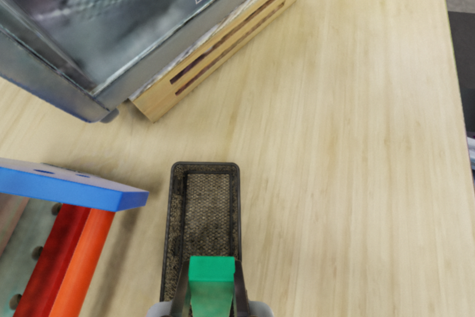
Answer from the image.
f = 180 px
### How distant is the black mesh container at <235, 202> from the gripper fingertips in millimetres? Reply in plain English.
Right now, the black mesh container at <235, 202> is 58 millimeters from the gripper tips.

